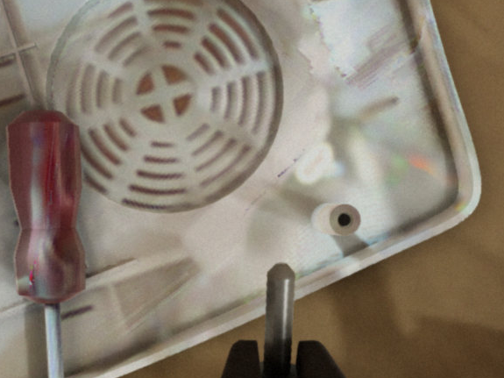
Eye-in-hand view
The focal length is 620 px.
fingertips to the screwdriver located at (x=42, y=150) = 110 mm
